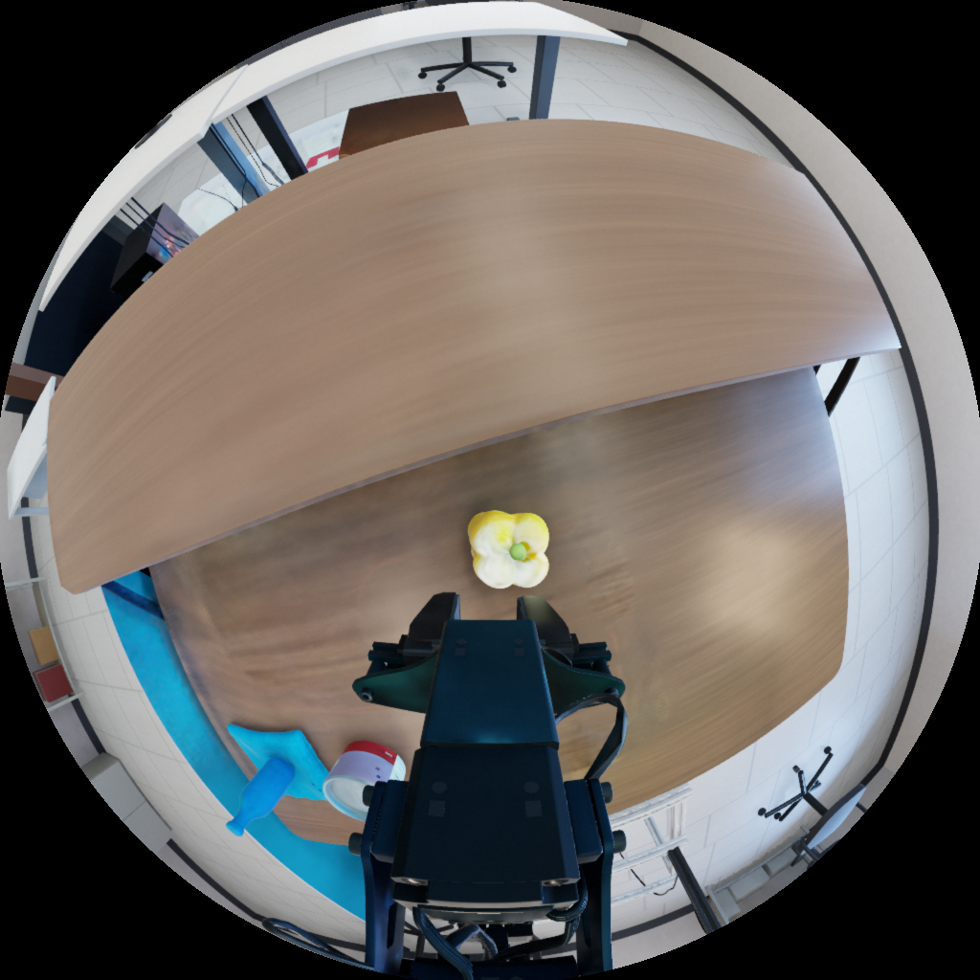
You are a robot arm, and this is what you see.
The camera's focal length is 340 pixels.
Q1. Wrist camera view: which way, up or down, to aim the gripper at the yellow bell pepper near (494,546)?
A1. Head up to aim at the yellow bell pepper near (494,546).

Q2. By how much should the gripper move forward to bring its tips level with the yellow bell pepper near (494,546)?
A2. Still 0.035 m.

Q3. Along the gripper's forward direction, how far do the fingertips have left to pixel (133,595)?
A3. Around 0.028 m to go.

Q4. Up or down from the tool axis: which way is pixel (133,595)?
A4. For pointing at pixel (133,595), the required vertical shift in gripper coordinates is down.

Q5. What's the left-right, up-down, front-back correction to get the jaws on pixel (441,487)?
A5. It's 0.034 m to the left, 0.047 m up and 0.088 m forward.

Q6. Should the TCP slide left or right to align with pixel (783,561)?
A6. The answer is right.

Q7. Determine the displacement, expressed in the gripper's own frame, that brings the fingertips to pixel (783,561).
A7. The fingertips will meet pixel (783,561) after a gripper-frame move of 0.293 m to the right, 0.024 m down and 0.073 m forward.

